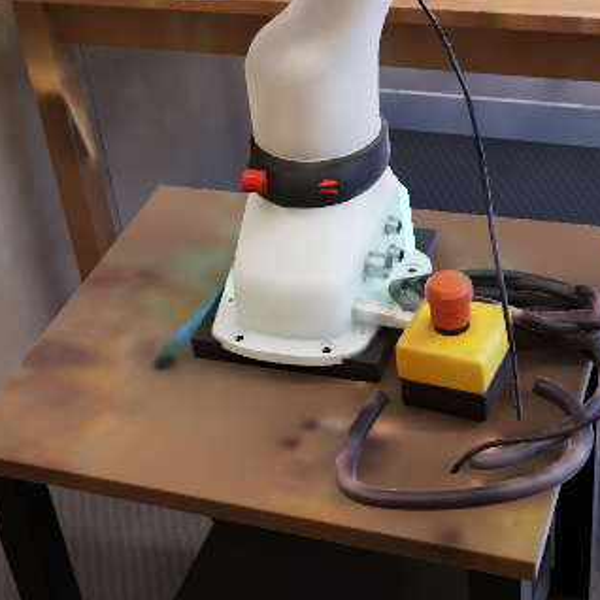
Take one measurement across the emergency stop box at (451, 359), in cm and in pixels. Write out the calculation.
Real size ≈ 9.6 cm
Edge pixels: (427, 411), (479, 303)
Apparent size = sqrt((479 - 427)^2 + (411 - 303)^2) = 120 px
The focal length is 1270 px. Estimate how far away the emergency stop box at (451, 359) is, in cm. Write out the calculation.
Distance = focal length * real size / apparent size = 1270 * 9.6 / 120 = 101.6 cm
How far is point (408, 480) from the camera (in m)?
0.97
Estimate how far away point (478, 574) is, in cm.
93.6
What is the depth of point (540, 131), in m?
2.44
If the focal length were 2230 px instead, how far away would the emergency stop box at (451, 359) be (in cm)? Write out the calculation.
Distance = focal length * real size / apparent size = 2230 * 9.6 / 120 = 178.4 cm
